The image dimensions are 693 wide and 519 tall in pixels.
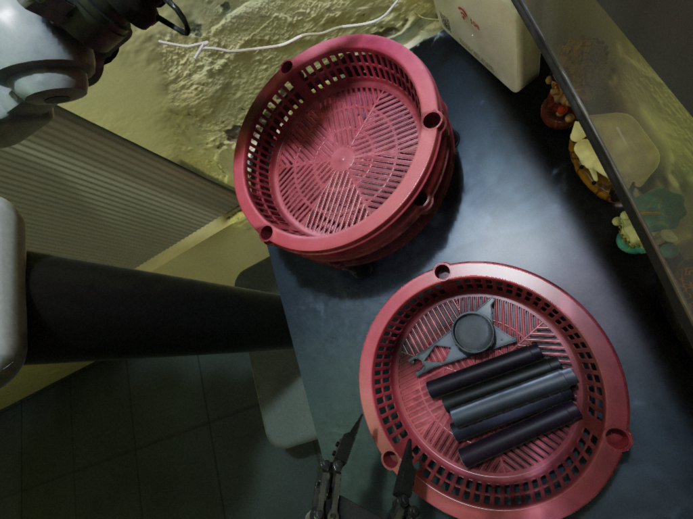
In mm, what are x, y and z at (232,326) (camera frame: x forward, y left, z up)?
(630, 197, -117)

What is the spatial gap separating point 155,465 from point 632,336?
1775mm

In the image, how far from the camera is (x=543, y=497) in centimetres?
40.1

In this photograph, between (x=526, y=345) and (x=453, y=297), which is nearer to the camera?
(x=526, y=345)

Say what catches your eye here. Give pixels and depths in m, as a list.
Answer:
- pink plastic basket (342, 117): 0.556 m
- black round cap (474, 340): 0.492 m
- gray triangular bracket (453, 354): 0.514 m
- dark tube (437, 384): 0.500 m

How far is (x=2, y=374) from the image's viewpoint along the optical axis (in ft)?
1.063

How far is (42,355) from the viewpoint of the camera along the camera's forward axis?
401mm

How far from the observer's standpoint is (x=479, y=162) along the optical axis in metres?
0.565

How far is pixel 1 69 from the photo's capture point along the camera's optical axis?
31.4cm

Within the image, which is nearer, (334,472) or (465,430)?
(334,472)

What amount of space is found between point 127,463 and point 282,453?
2.742 ft

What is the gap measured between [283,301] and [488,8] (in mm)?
538

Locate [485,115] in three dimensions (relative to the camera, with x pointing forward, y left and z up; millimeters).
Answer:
(575, -220, 227)

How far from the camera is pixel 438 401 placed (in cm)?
51.8

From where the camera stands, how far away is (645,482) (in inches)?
16.28

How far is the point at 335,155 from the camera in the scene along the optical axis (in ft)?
1.792

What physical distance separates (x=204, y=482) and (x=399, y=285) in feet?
4.392

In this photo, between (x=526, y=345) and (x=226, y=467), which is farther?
(x=226, y=467)
